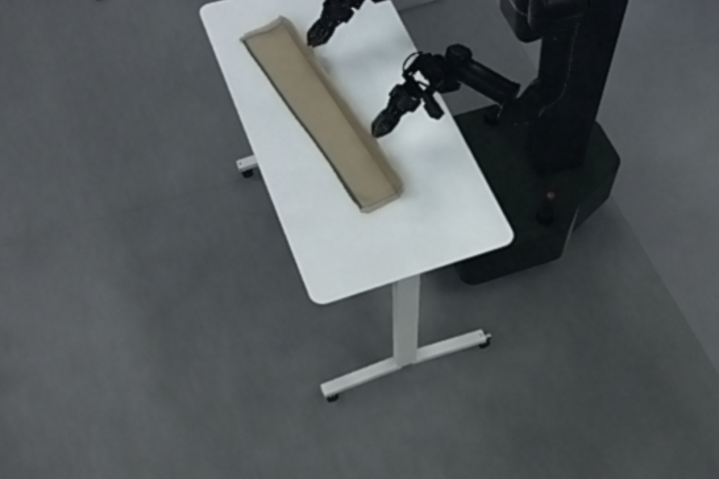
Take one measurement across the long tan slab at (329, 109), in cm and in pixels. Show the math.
True size: about 15.7 cm
Edge pixels: (303, 128), (346, 99)
Size in pixels = sqrt((346 - 303)^2 + (128 - 99)^2) = 52 px
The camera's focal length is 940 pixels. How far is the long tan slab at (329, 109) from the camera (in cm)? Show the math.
Distance = focal length * true size / size in pixels = 940 * 15.7 / 52 = 283.8 cm
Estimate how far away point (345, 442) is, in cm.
317.6
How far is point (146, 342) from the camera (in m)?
3.330
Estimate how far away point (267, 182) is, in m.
2.717
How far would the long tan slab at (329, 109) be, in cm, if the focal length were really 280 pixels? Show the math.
Distance = focal length * true size / size in pixels = 280 * 15.7 / 52 = 84.5 cm
